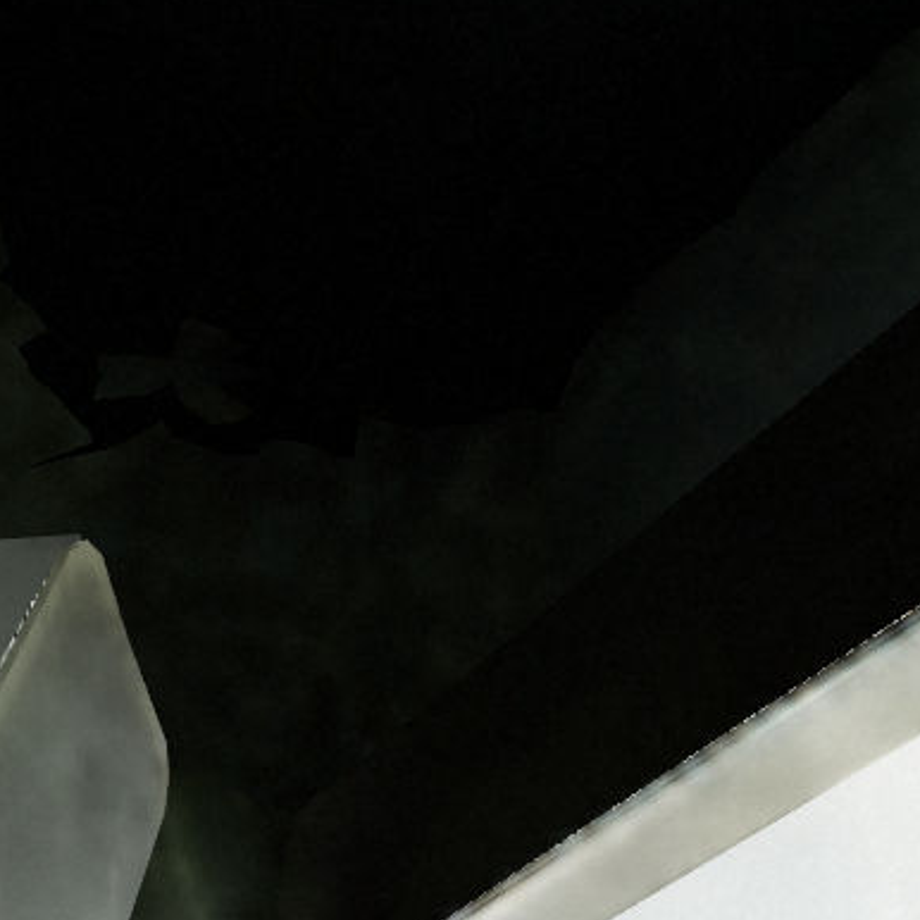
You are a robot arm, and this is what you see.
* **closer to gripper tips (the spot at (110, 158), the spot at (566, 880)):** the spot at (566, 880)
